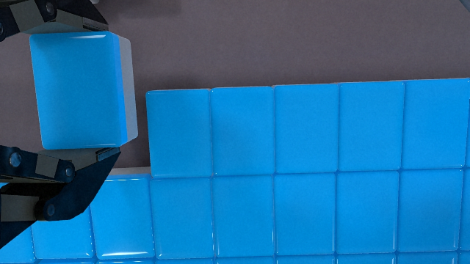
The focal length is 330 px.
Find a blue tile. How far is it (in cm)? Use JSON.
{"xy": [84, 102], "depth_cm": 14.5}
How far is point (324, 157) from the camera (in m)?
0.189
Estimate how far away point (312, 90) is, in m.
0.183
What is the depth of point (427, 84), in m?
0.182
